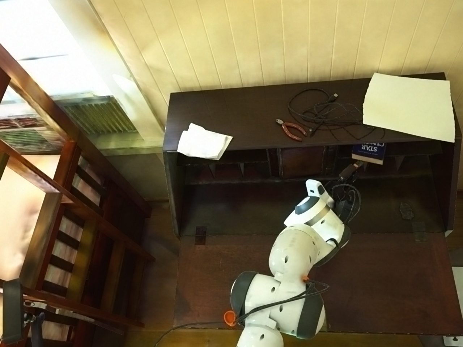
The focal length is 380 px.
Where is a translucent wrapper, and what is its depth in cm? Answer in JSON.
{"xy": [406, 212], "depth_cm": 137.5}
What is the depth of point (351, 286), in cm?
130.1
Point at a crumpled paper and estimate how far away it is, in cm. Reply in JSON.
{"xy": [199, 148], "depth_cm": 134.4}
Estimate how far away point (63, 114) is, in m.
1.556
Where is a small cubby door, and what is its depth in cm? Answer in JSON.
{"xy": [308, 160], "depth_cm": 139.7}
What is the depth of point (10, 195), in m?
1.672
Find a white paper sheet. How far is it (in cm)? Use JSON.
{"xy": [409, 102], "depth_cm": 129.1}
